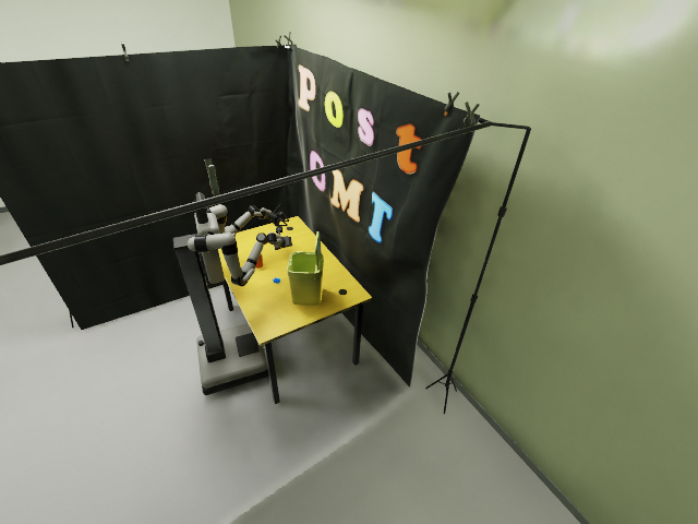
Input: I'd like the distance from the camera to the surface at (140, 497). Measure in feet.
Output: 7.4ft
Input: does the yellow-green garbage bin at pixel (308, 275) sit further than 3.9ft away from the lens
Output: yes
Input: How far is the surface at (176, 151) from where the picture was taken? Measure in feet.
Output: 9.2ft
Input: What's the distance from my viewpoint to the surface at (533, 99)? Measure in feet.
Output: 5.6ft
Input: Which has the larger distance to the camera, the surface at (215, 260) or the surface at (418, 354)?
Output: the surface at (418, 354)
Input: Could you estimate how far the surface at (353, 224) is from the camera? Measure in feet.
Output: 9.0ft
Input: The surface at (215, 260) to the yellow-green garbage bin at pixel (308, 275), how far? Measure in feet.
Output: 1.8ft
